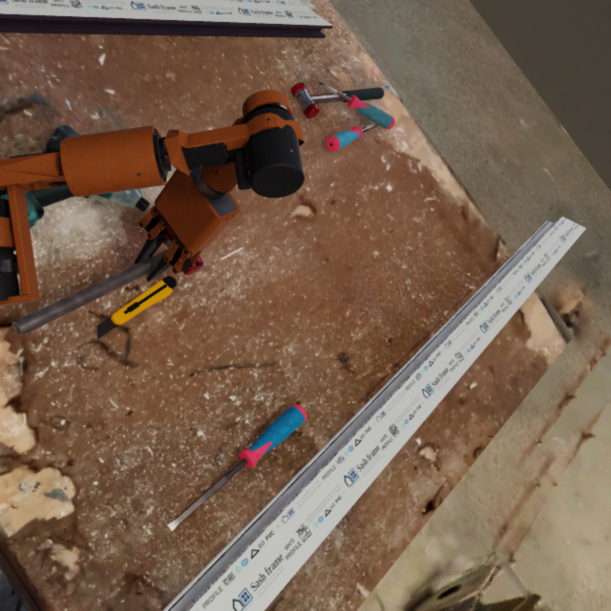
Does the yellow utility knife seen at (133, 307) lie farther from the camera than point (205, 26)?
nope
The red faced mallet seen at (79, 301) closer than 200 cm to the lens?
yep
How far does the camera sit from the white window frame profile seen at (239, 573)? Round it.
83 cm
